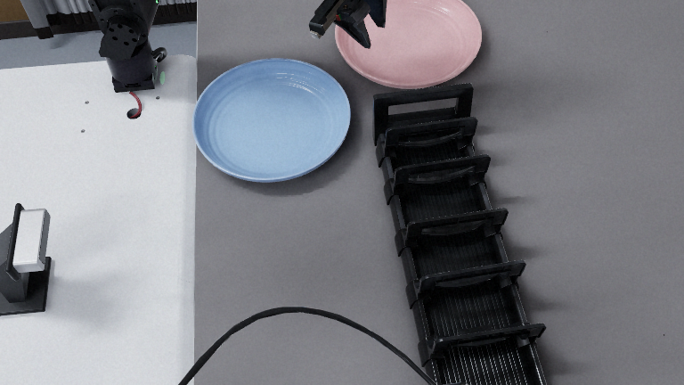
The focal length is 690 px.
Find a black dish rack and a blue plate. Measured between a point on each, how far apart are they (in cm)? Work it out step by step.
Black dish rack: pixel (422, 144), depth ≈ 82.8 cm
Blue plate: pixel (289, 102), depth ≈ 90.0 cm
Offset in the image plane ≈ 17.6 cm
Depth offset = 90.0 − 82.8 = 7.2 cm
Straight-line distance = √(offset in the image plane² + depth offset²) = √(17.6² + 7.2²) = 19.0 cm
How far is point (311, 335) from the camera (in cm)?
72.2
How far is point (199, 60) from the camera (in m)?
0.955
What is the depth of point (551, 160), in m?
0.844
